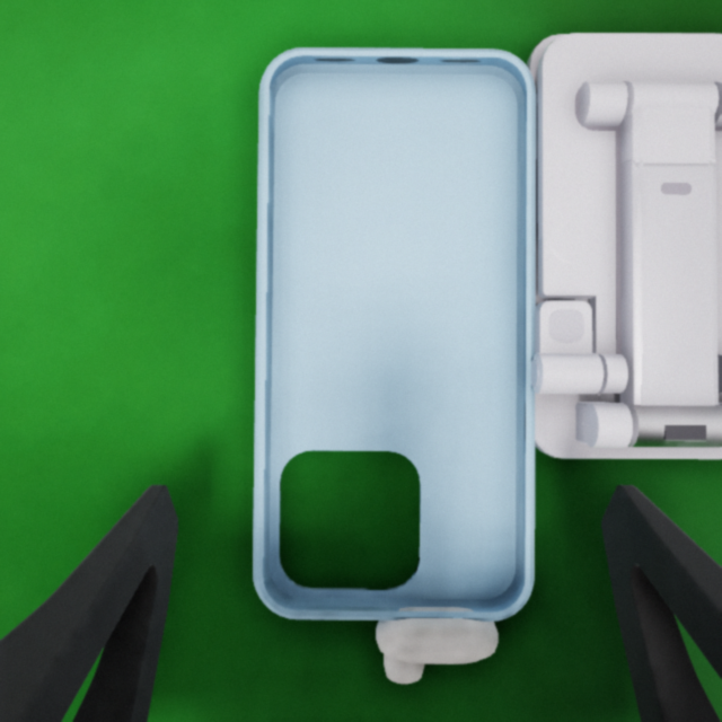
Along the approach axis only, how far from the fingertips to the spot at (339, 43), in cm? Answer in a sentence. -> The forward distance from the fingertips along the tool axis to the spot at (339, 43) is 11.3 cm.
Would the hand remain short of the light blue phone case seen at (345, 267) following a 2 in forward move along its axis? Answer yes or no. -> Yes.
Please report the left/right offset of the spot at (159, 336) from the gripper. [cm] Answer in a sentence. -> The lateral move that lines the hand up with the spot at (159, 336) is 6.2 cm left.
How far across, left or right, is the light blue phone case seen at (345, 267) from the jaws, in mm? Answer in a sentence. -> Measured left/right from the fingertips, the light blue phone case seen at (345, 267) sits 10 mm left.
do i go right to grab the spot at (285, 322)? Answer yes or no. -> No.
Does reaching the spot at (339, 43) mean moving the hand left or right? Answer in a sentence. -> To center on the spot at (339, 43), the arm must translate left.
